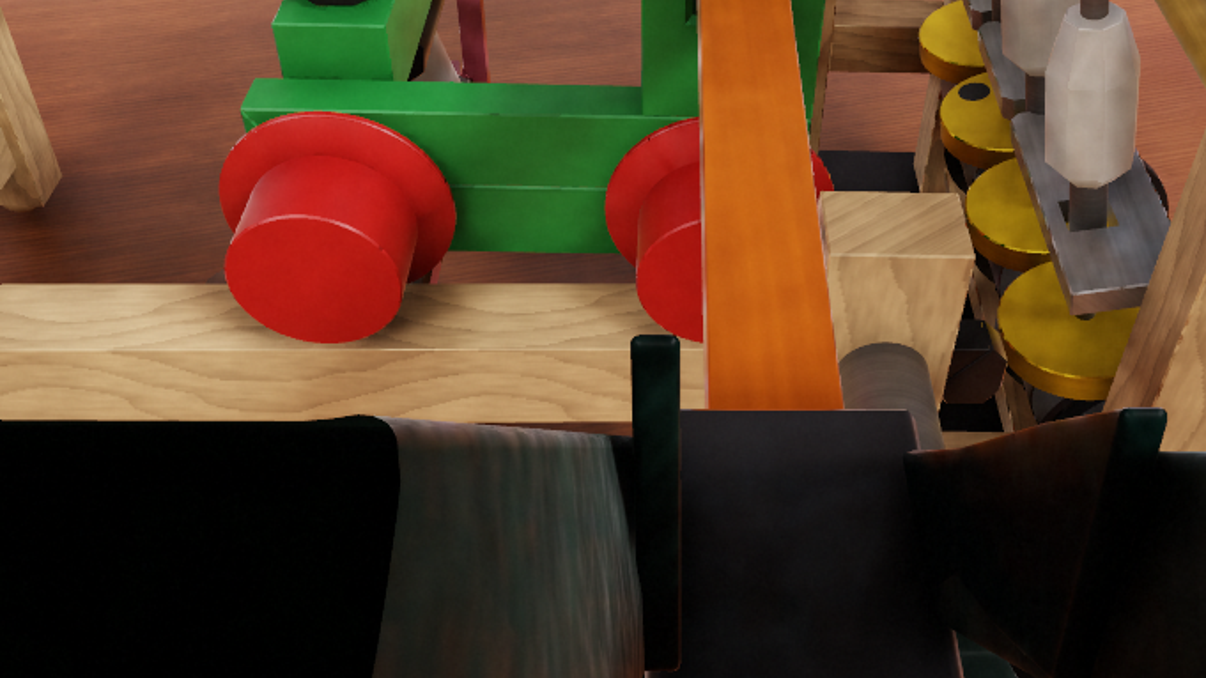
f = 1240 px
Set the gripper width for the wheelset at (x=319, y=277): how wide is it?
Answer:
about 3.3 centimeters
